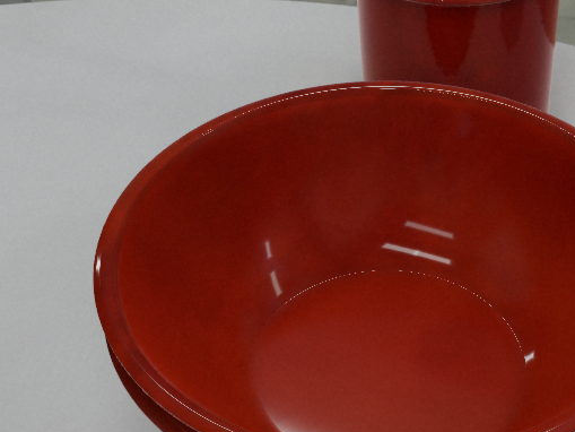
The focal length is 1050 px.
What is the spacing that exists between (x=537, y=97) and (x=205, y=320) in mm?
171

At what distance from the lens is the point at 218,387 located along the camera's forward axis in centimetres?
31.6

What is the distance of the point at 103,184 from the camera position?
442 mm

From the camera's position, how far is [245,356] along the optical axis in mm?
334

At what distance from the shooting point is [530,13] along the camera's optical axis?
15.17 inches

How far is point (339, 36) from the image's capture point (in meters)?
0.521

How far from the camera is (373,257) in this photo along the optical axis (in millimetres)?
364

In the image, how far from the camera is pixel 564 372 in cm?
30.8

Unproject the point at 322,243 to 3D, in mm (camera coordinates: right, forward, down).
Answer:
(12, 363, 10)

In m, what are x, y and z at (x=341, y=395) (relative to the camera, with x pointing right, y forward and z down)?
(0.017, 0.320, 0.055)

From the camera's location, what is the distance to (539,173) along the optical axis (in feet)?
1.110

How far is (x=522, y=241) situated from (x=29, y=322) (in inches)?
6.88

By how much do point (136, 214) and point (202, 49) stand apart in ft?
0.733

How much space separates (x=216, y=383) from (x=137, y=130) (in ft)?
0.601

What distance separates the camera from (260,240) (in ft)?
1.163

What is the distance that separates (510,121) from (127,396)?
0.506ft

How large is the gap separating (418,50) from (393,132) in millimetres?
50

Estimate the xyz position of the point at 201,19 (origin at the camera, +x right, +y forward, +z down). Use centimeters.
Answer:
(-4.3, 54.6, -10.0)
